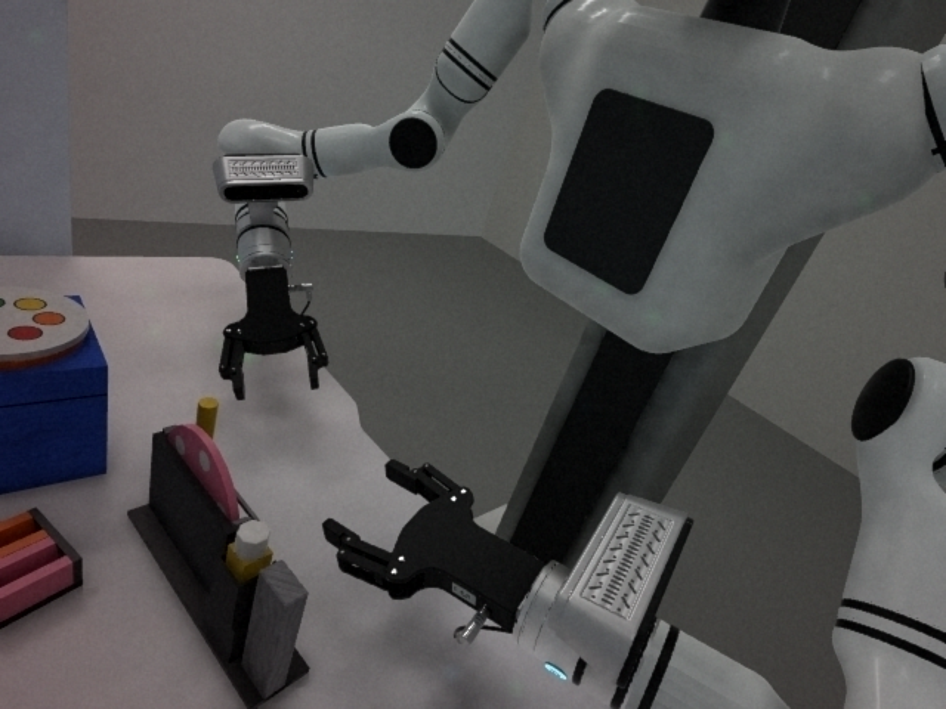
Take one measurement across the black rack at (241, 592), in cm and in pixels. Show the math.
Physical span ≈ 20.0 cm
Edges: (152, 449), (296, 680)
Span in pixels = √((296 - 152)² + (680 - 449)²) = 272 px
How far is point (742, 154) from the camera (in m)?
0.419
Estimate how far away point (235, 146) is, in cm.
66.2
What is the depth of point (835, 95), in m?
0.387
